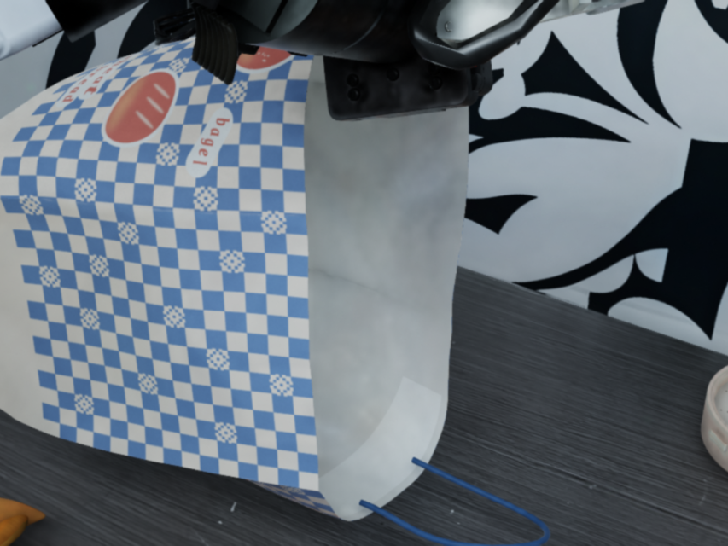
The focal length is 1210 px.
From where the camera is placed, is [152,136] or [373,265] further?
[373,265]

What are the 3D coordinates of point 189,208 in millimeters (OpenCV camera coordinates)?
(-90, -33, 631)

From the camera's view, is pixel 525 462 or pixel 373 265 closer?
pixel 373 265

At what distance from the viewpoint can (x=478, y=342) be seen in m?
1.070

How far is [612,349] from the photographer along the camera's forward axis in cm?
106.6

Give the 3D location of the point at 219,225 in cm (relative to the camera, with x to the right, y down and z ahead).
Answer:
(-7.5, -2.5, 63.0)

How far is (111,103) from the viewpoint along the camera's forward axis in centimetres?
66.5

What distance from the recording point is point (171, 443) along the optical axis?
69.3cm

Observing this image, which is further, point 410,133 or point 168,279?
point 410,133

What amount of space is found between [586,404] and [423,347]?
0.239m

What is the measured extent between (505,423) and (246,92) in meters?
0.454

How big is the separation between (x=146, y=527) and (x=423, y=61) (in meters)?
0.504

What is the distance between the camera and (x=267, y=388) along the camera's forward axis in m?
0.655

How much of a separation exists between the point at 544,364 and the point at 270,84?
50.7 centimetres

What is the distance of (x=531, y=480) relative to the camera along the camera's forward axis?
928 mm

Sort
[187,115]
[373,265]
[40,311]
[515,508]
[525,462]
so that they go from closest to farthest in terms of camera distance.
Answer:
[187,115] → [40,311] → [515,508] → [373,265] → [525,462]

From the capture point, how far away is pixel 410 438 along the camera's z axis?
818mm

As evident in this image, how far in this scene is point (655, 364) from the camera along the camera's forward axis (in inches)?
41.29

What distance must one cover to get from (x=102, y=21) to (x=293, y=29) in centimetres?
6.3

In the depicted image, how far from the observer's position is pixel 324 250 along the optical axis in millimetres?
893

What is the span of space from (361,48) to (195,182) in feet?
0.634

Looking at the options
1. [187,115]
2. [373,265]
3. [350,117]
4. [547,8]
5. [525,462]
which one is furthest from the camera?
[525,462]

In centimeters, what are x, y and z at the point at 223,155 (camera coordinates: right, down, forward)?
(-7.2, -6.0, 62.4)
